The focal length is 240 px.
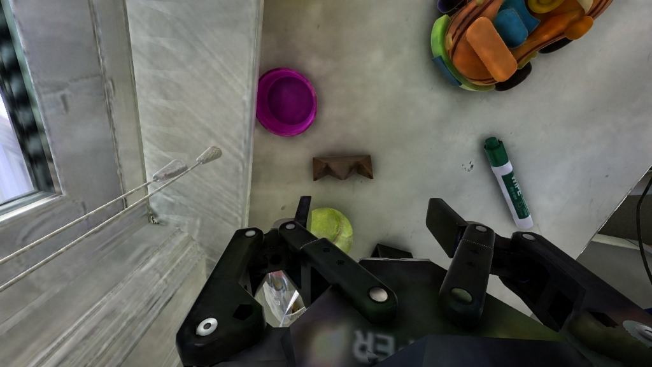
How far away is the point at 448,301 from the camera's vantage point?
0.070 metres

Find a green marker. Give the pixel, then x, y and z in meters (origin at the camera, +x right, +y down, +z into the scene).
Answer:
[505, 178], at (0.189, -0.005, 0.248)

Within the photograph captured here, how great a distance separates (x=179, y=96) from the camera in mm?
174

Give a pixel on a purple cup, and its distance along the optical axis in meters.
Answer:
(279, 93), 0.235 meters

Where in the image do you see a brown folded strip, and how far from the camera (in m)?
[363, 165], 0.243 m

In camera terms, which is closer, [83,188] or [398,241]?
[83,188]

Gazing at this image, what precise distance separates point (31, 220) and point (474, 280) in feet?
0.711

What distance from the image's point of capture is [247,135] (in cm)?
18.4

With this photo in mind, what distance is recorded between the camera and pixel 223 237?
8.81 inches

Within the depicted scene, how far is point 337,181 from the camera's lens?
0.274m

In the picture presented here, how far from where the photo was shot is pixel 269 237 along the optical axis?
11.7cm

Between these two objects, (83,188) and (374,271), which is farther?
(83,188)

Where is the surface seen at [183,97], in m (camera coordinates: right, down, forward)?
(-0.106, -0.064, 0.174)

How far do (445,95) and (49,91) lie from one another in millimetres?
290

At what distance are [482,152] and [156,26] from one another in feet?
1.009

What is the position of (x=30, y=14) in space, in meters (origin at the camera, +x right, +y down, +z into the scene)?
(-0.141, -0.081, 0.112)

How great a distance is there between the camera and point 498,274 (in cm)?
11.4

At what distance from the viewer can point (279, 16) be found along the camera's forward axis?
8.37 inches

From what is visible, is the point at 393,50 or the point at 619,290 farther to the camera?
the point at 619,290

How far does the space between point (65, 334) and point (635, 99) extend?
48.2cm
